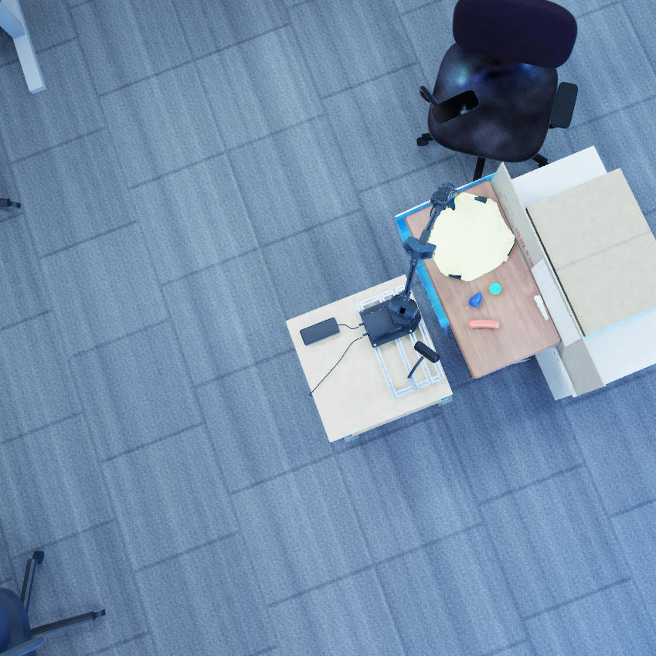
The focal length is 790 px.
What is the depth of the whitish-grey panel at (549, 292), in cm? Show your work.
Real size ≈ 30.5 cm
Edge pixels: (537, 263), (572, 342)
Size in the image = √((572 - 537)² + (342 - 263)²) = 86 px
Depth = focal length · real size / size in the image = 790 · 30.5 / 86 = 280.2 cm
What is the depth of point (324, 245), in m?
3.62
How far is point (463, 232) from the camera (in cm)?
292.1
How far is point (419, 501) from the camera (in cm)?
340.3
